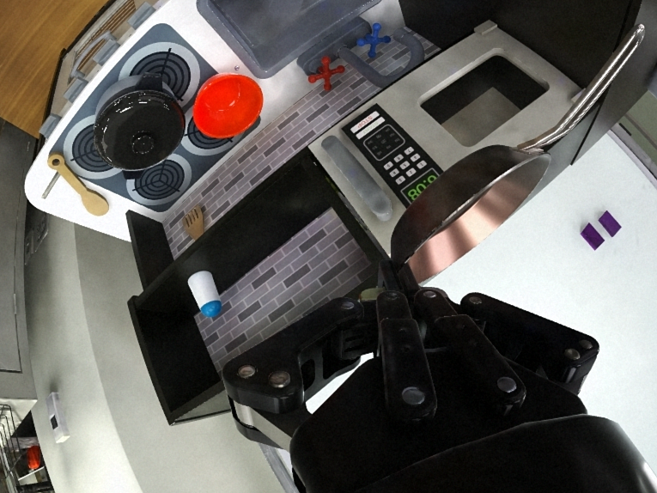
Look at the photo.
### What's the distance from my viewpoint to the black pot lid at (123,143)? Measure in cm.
approx. 34.0 centimeters

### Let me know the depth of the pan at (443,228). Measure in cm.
approx. 22.8 centimeters

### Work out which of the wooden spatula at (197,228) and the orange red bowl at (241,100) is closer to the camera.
the orange red bowl

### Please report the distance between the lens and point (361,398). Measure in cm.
approx. 8.0 centimeters

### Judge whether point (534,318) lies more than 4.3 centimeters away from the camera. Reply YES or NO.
YES

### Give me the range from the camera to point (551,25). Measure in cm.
approx. 22.6 centimeters

